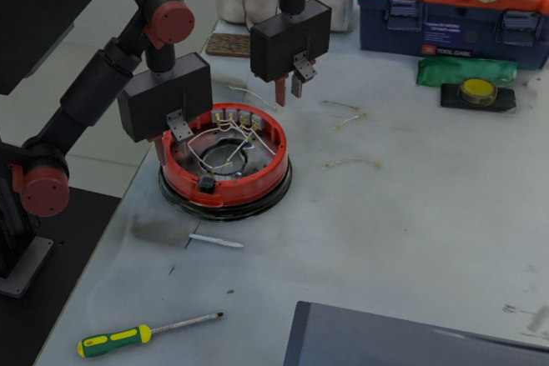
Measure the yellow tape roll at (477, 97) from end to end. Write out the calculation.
Real size ≈ 7.0 cm
Endpoints: (459, 87), (496, 96)
Size in pixels = √((496 − 459)² + (96 − 87)²) = 38 px
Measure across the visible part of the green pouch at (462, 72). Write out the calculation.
Real size ≈ 19.0 cm
Endpoints: (418, 72), (516, 72)
Size in pixels = 516 − 418 = 98 px
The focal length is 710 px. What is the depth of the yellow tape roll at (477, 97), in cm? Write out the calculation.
Distance = focal length × real size / size in pixels = 710 × 7.0 / 38 = 130.8 cm
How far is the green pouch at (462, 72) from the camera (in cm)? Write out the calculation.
Distance = focal length × real size / size in pixels = 710 × 19.0 / 98 = 137.7 cm
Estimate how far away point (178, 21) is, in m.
0.898
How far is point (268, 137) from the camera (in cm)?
128.9
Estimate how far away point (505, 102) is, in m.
1.358
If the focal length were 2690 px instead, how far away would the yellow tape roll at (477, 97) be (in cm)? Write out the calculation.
Distance = focal length × real size / size in pixels = 2690 × 7.0 / 38 = 495.5 cm
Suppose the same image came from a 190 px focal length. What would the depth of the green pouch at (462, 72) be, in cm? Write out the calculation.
Distance = focal length × real size / size in pixels = 190 × 19.0 / 98 = 36.8 cm
